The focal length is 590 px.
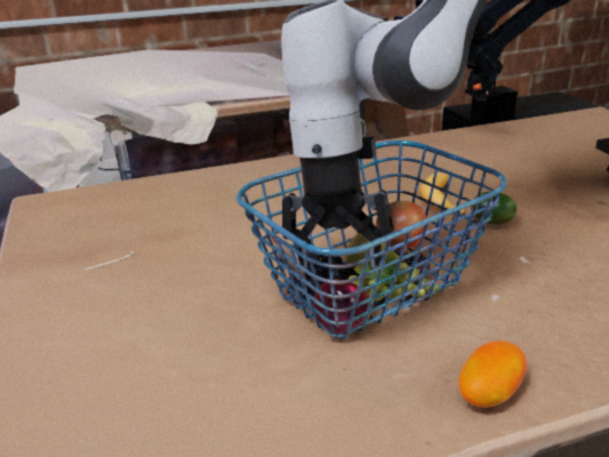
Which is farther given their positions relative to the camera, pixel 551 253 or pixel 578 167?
pixel 578 167

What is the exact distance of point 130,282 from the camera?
93.4cm

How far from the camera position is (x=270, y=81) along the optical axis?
6.632 ft

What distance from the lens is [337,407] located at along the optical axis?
68.8cm

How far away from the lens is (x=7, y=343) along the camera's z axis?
0.806m

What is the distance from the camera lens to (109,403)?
0.700 meters

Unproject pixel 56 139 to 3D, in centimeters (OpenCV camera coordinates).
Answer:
(-68.7, -24.5, 161.5)

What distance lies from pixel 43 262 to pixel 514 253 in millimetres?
791

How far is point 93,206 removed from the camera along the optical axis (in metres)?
1.190

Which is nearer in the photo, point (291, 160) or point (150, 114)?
point (291, 160)

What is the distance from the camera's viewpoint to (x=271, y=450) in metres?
0.634

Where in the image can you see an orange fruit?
[482,381]

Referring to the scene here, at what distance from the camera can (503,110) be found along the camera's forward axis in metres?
1.625

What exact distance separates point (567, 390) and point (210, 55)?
2068 mm

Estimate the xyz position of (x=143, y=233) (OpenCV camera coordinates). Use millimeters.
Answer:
(-297, 9, 1079)

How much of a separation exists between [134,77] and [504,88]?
128.0 centimetres

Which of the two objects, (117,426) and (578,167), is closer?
(117,426)

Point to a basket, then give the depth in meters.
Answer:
(290, 258), 0.748 meters

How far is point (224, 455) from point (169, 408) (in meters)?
0.101

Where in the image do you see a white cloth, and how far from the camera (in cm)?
(152,89), 198.9 cm
